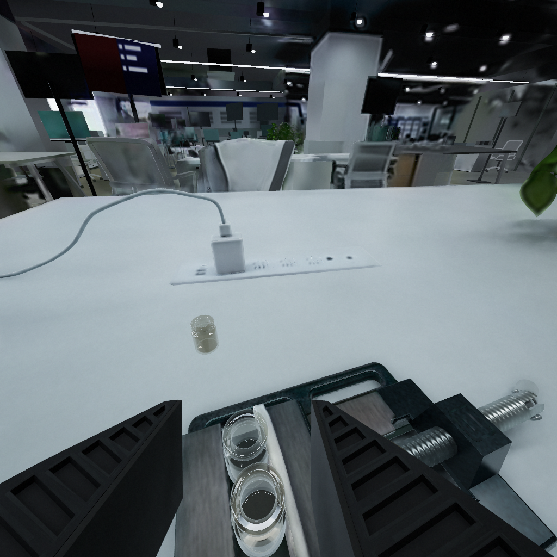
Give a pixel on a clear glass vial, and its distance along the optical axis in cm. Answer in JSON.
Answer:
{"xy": [259, 502], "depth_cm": 10.2}

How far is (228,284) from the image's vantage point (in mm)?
306

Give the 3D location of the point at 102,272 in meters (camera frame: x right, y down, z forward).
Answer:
(-0.252, -0.008, 0.331)

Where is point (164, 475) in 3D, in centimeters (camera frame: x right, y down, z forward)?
(-2.6, 4.5, 5.3)

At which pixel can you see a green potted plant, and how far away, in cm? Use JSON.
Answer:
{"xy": [544, 189], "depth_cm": 39.0}

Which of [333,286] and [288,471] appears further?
[333,286]

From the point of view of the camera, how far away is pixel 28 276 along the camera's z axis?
0.321 metres

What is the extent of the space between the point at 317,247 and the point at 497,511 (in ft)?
1.147

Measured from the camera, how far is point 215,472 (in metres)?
0.097

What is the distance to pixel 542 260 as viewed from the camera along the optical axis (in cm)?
37.2

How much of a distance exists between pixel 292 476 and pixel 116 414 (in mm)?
136

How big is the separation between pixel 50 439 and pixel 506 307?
0.430 meters

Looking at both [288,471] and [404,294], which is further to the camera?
[404,294]

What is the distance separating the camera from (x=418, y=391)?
153 millimetres

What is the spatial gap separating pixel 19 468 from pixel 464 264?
50.9cm

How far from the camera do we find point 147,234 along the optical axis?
46.6 cm

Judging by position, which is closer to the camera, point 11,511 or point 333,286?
point 11,511

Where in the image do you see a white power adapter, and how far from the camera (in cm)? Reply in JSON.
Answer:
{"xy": [235, 262], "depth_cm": 31.7}

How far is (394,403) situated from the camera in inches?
5.72

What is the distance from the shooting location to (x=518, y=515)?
10.2 cm

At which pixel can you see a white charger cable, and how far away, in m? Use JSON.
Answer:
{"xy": [227, 229], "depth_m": 0.300}
